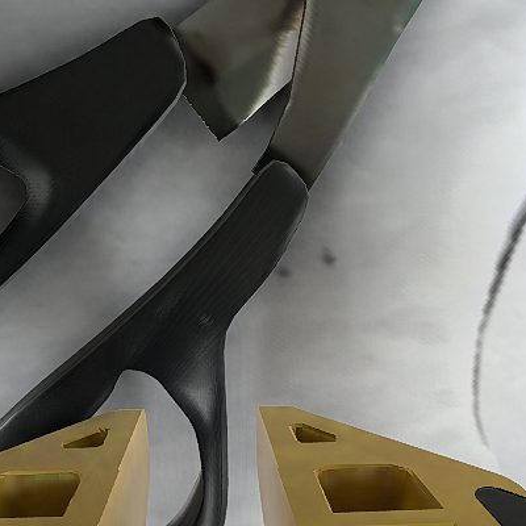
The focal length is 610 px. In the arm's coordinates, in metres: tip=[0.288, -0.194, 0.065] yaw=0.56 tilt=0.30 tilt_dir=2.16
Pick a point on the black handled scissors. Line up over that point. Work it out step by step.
Black handled scissors: at (80, 122)
Spot straight below the gripper: (199, 413)
Gap right in the image ≈ -0.014 m
Gap up in the image ≈ 0.048 m
Image right, in the arm's axes = (cos(yaw), sin(yaw)) = (cos(0.56), sin(0.56)) = (0.847, 0.531)
Image up, in the arm's axes = (-sin(yaw), cos(yaw)) = (-0.531, 0.847)
Move = gap right × image right + gap up × image up = -0.014 × (0.847, 0.531) + 0.048 × (-0.531, 0.847) = (-0.037, 0.033) m
Goal = tip + move = (0.288, -0.194) + (-0.037, 0.033) = (0.251, -0.161) m
Length of the move = √((-0.037)² + 0.033²) = 0.050 m
Lined up already (within 0.02 m)? 0.050 ≥ 0.02, so no
